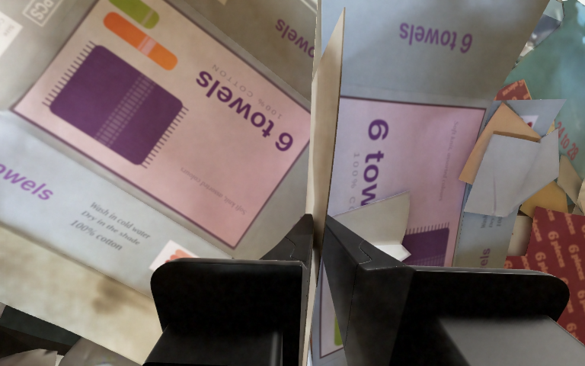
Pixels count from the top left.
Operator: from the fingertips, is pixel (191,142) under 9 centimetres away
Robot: no
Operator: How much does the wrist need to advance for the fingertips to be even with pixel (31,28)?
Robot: About 128 millimetres, forward only.
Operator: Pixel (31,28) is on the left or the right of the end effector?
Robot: Left!
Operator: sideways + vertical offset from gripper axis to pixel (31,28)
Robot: The gripper should go 276 millimetres to the left and 140 millimetres up.
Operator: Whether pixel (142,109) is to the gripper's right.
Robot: no
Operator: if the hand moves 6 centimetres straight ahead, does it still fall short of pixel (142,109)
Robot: yes
